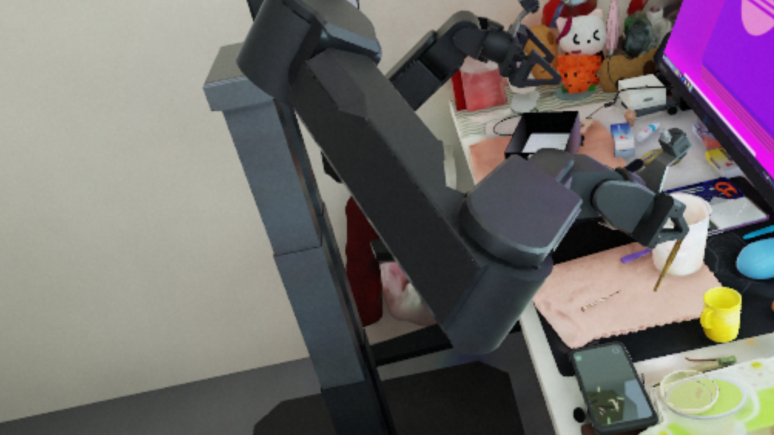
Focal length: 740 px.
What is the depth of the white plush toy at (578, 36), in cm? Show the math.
Physical size ≈ 10.7 cm
Edges: (558, 36), (605, 36)
Size in the image = 605 - 558 = 47 px
Distance from the camera = focal length * physical size / size in the image = 740 * 10.7 / 47 = 168.5 cm
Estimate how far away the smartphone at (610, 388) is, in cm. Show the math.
Physical size ≈ 8.0 cm
Edges: (583, 398), (639, 378)
Size in the image = sqrt((639 - 583)^2 + (398 - 378)^2) = 59 px
Distance from the camera = focal length * physical size / size in the image = 740 * 8.0 / 59 = 100.3 cm
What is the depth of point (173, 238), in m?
2.002
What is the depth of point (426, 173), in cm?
63.0
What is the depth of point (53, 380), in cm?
221.5
